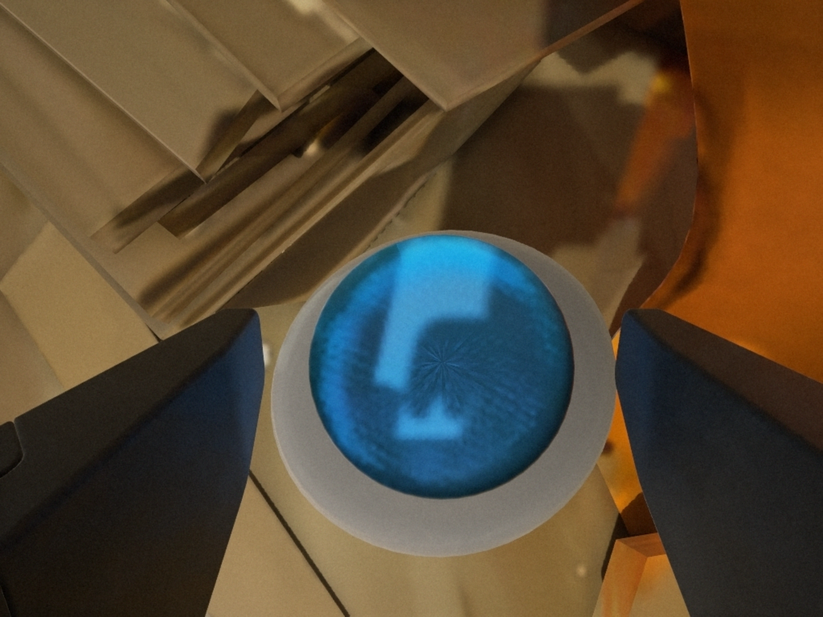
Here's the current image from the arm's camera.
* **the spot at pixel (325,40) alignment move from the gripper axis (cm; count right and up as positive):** [-2.2, 2.7]
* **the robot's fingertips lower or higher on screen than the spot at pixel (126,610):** higher
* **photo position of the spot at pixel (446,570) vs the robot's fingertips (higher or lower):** lower
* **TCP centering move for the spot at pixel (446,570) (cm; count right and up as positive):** [1.1, -18.4]
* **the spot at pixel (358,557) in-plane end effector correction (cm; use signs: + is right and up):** [-2.5, -18.0]
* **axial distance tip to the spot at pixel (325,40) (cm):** 8.3
